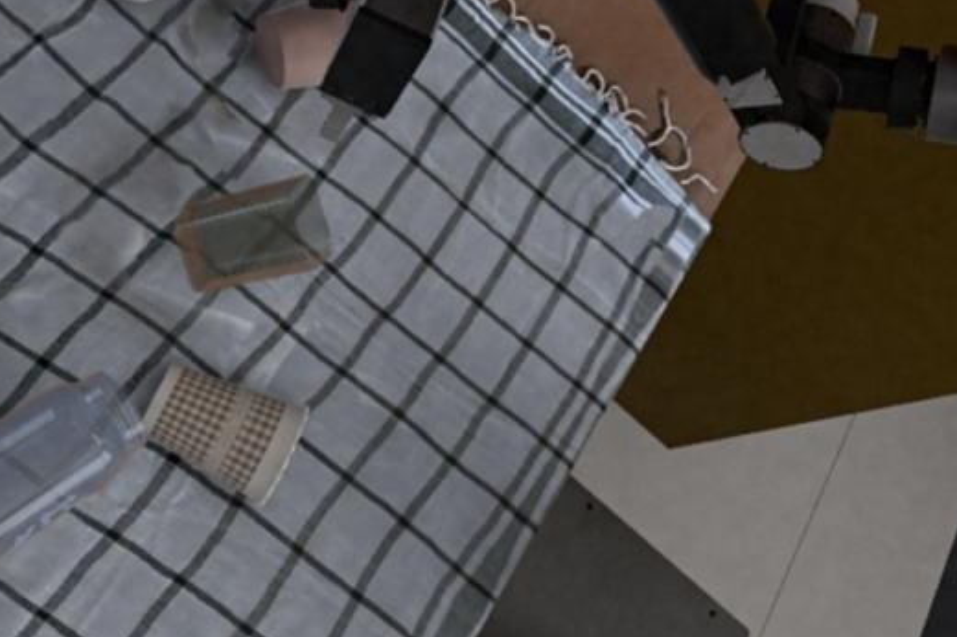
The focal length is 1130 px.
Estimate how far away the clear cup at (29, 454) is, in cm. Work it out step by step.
True span ≈ 6.9 cm
Endpoints: (5, 416), (66, 511)
Span in pixels = √((66 − 5)² + (511 − 416)²) = 113 px
Distance from the camera = focal length × true span / span in pixels = 1130 × 6.9 / 113 = 69.0 cm
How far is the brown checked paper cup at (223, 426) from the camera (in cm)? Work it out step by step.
True span ≈ 9.6 cm
Endpoints: (156, 393), (288, 459)
Span in pixels = √((288 − 156)² + (459 − 393)²) = 148 px
Distance from the camera = focal length × true span / span in pixels = 1130 × 9.6 / 148 = 73.3 cm
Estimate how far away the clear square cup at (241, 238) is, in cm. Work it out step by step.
True span ≈ 10.6 cm
Endpoints: (180, 255), (325, 217)
Span in pixels = √((325 − 180)² + (255 − 217)²) = 150 px
Distance from the camera = focal length × true span / span in pixels = 1130 × 10.6 / 150 = 79.9 cm
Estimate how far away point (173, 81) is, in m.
0.850
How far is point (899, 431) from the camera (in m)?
2.104
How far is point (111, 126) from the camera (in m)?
0.818
